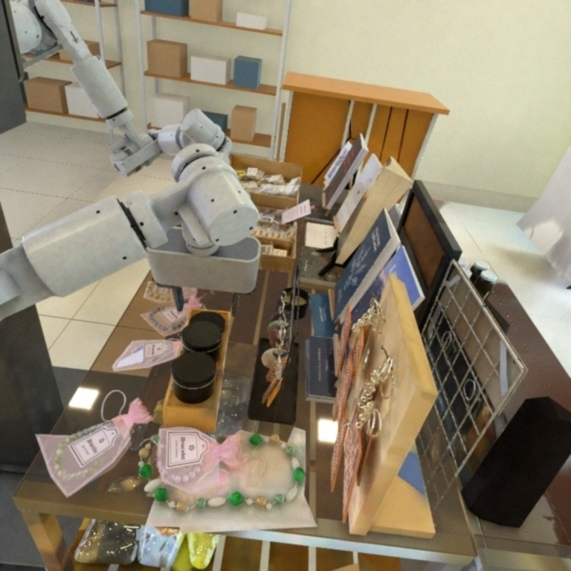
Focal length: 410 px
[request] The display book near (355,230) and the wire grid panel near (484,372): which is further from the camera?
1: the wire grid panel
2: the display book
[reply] 2
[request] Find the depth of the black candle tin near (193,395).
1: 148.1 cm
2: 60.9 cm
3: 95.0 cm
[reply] 2
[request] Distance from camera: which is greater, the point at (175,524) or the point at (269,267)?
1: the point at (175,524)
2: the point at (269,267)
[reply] 2
